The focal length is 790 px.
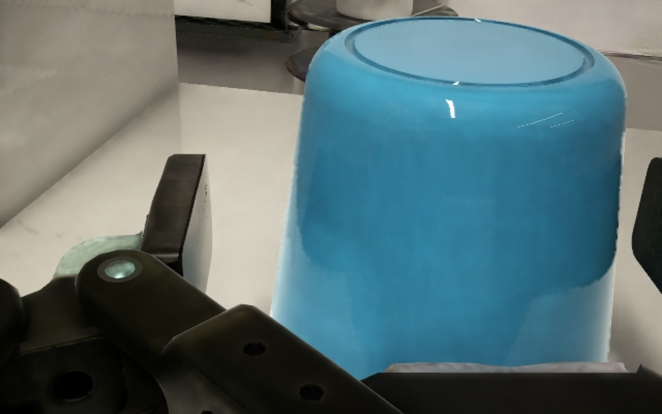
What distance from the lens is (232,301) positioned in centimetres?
21.6

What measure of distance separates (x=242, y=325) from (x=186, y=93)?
0.950 feet

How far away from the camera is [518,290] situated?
0.13m

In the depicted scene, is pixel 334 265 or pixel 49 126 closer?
pixel 334 265

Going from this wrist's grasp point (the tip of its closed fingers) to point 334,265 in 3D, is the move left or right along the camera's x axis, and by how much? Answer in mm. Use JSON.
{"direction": "left", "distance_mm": 18}

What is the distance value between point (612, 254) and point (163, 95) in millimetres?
261

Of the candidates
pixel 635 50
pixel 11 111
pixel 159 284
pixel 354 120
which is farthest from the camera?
pixel 635 50

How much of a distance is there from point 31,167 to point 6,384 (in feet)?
0.57

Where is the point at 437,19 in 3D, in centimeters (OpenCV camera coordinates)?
(2.2, -3.8, 16.1)

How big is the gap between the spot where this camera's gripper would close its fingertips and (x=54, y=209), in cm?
14.5

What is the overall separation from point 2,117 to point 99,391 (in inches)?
6.31

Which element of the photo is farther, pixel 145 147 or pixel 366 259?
pixel 145 147

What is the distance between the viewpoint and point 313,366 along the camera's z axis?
0.273 ft

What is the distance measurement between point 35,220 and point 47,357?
6.39 inches

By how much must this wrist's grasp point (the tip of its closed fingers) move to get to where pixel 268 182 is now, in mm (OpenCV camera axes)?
(-41, -1, 118)

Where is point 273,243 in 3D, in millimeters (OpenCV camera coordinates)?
(-18, 11, 245)

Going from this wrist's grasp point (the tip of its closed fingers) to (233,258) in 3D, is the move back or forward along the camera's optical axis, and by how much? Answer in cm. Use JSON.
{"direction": "forward", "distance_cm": 7.0}

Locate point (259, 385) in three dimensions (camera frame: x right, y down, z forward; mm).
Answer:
(-7, 18, 81)

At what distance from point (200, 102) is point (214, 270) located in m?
0.14

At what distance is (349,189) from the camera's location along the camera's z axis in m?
0.13

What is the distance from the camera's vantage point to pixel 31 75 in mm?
255

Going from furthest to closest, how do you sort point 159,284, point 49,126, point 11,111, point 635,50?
point 635,50
point 49,126
point 11,111
point 159,284

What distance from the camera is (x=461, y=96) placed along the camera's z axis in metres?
0.12

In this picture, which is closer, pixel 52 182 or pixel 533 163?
pixel 533 163

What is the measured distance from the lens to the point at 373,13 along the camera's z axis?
0.91m

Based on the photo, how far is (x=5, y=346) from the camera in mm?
97

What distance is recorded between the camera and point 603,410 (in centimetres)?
8.8
